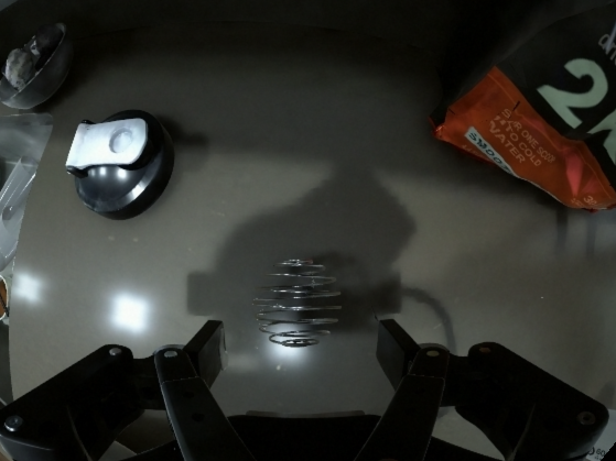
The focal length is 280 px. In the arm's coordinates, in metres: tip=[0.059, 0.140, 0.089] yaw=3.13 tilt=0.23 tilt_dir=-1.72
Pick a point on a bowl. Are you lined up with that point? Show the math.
Bowl: at (35, 90)
Where the gripper would land: (298, 321)
Offset right in the picture ≈ -0.297 m
Offset up in the picture ≈ 0.201 m
Picture right, in the arm's axes = (cos(yaw), sin(yaw)) = (cos(3.13), sin(3.13)) = (-1.000, 0.012)
Picture up, in the arm's axes = (-sin(yaw), cos(yaw)) = (-0.012, -1.000)
Move = offset right · picture right + offset up · picture up = -0.297 · (-1.000, 0.012) + 0.201 · (-0.012, -1.000) = (0.295, -0.205) m
Target = tip + move = (0.059, 0.140) + (0.295, -0.205) = (0.354, -0.065) m
Length of the move = √(0.295² + (-0.205)²) = 0.359 m
Lined up (within 0.02 m)? 0.359 ≥ 0.02, so no
